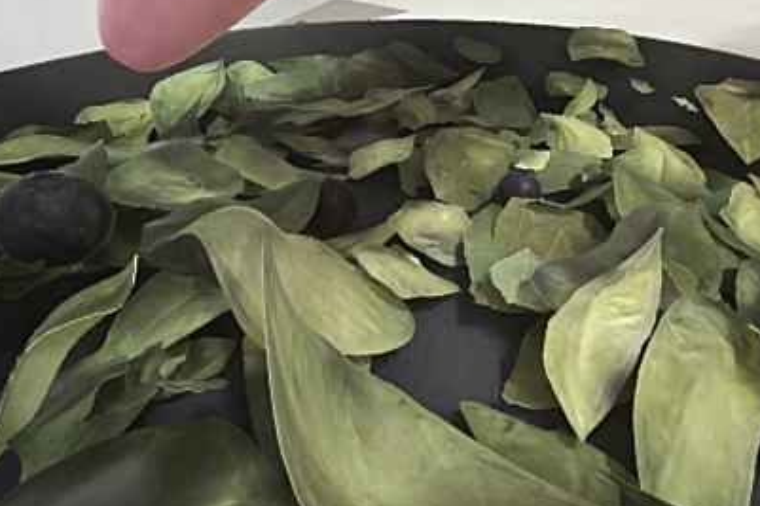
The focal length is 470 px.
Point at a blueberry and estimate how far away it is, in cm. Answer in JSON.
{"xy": [23, 232], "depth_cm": 7.3}
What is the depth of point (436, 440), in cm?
6.0
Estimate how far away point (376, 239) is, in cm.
10.3
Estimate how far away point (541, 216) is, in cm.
10.7
